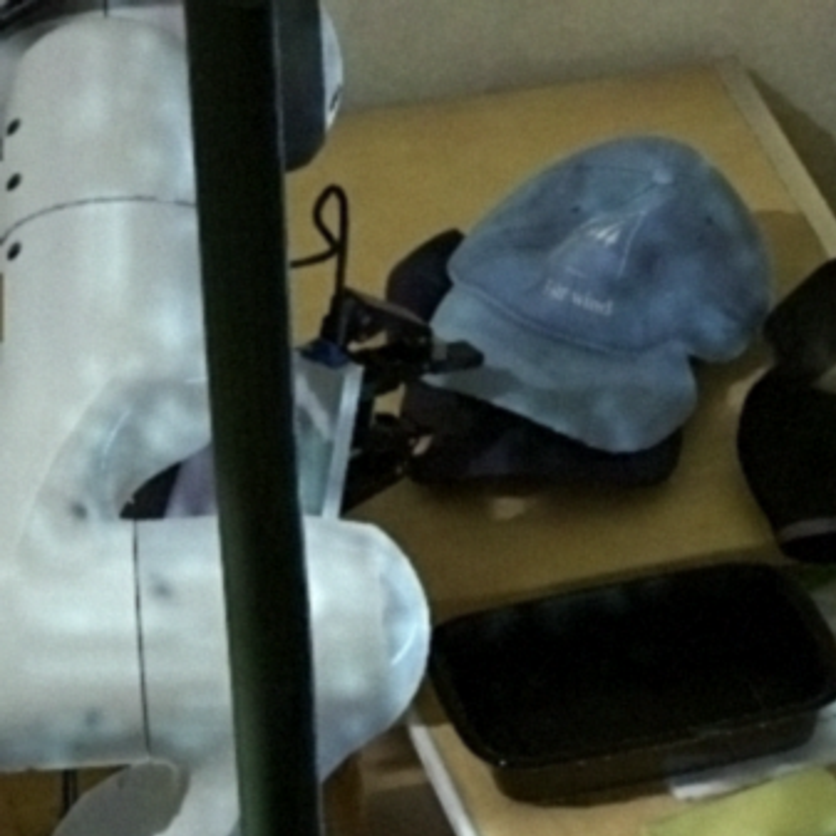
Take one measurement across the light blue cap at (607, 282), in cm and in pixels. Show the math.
Real span ≈ 18.0 cm
Opposite edges: (470, 230), (753, 338)
Span in the image = √((753 - 470)² + (338 - 230)²) = 303 px
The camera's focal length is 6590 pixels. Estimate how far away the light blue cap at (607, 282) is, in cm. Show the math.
Depth = focal length · real span / span in the image = 6590 · 18.0 / 303 = 391.5 cm
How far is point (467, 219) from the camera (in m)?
4.068
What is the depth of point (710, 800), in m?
3.631
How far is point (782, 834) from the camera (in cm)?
356.2
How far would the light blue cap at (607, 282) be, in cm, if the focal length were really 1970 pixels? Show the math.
Depth = focal length · real span / span in the image = 1970 · 18.0 / 303 = 117.0 cm
